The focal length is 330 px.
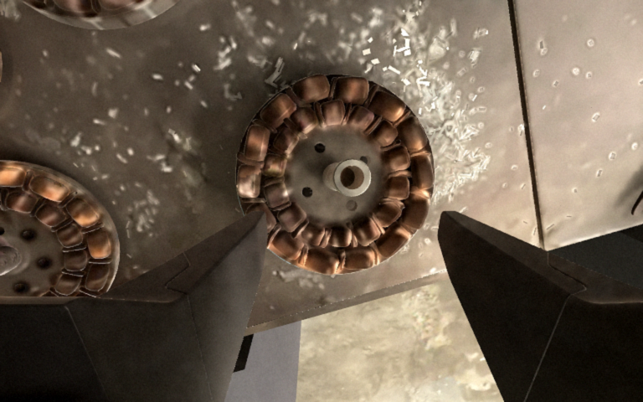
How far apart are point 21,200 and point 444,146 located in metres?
0.32

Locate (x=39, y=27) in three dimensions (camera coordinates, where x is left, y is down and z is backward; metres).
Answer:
(0.199, -0.123, -0.235)

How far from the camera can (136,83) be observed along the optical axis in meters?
0.25

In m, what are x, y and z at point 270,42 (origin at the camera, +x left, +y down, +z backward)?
(0.036, -0.114, -0.239)

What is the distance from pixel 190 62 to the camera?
0.24 m

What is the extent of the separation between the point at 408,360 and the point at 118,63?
1523 mm

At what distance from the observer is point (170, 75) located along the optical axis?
9.68 inches

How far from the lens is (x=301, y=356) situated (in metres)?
1.37

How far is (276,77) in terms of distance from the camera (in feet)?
0.81

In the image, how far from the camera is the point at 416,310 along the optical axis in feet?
4.41

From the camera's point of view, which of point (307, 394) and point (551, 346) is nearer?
point (551, 346)

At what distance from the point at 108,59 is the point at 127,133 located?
5.3 centimetres

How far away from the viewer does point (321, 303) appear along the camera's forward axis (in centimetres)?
31.0

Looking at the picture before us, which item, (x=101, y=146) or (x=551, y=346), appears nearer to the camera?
(x=551, y=346)

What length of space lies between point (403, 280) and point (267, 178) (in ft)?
0.53

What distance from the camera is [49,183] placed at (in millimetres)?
240

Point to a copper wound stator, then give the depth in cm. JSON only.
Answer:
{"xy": [276, 175], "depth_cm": 22.2}

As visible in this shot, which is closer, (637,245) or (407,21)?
(407,21)
